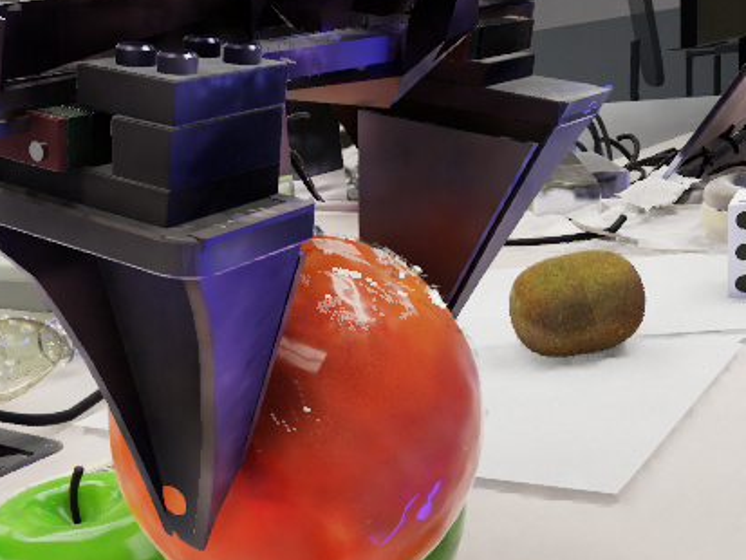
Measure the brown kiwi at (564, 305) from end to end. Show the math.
Actual span ≈ 7.1 cm
Endpoints: (509, 317), (644, 290)
Apparent span = √((644 - 509)² + (317 - 290)²) = 138 px
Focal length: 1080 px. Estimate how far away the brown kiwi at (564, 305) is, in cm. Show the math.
Distance from the camera = focal length · actual span / apparent span = 1080 · 7.1 / 138 = 55.6 cm
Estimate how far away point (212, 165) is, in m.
0.140
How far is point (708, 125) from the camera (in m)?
0.968
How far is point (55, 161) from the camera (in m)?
0.138
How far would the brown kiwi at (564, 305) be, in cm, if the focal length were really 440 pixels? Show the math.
Distance from the camera = focal length · actual span / apparent span = 440 · 7.1 / 138 = 22.6 cm
